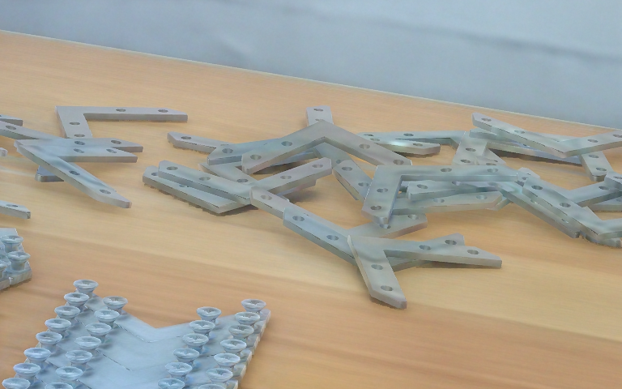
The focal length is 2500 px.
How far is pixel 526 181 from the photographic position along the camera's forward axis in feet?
2.475

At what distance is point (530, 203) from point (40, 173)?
14.6cm

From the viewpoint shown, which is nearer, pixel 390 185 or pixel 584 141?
pixel 390 185

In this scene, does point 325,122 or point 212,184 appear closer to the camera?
point 212,184

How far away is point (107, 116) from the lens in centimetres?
81.5

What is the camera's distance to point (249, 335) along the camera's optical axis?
61.8 centimetres

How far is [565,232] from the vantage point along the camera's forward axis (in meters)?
0.731

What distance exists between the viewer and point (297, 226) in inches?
27.63

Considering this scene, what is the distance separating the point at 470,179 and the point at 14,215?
13.7 centimetres

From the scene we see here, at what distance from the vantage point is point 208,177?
2.440 ft

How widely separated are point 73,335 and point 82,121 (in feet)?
0.642

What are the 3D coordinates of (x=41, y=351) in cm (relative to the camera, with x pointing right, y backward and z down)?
(-6.4, -59.4, 3.7)

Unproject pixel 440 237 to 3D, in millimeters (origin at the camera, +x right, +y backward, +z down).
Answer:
(37, -711, 12)

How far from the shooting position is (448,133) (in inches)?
32.37

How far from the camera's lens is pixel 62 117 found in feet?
2.644

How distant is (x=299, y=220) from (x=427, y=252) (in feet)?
0.129

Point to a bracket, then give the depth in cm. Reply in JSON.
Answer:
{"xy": [377, 275], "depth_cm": 67.3}

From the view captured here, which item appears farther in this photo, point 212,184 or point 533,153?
point 533,153
